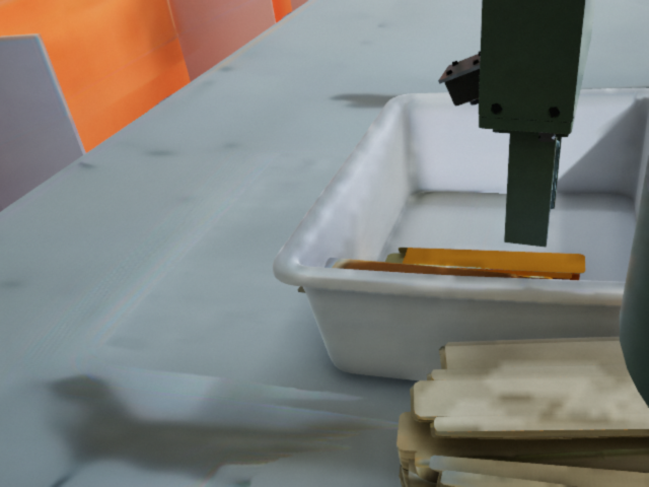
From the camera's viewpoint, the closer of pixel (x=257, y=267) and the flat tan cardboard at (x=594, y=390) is the flat tan cardboard at (x=594, y=390).
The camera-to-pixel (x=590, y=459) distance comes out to 30.9 centimeters.
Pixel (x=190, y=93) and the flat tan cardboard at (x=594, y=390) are 88.2 centimeters apart.
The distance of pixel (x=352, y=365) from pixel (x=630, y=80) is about 61.3 centimeters.
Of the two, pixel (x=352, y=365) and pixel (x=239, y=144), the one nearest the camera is pixel (x=352, y=365).
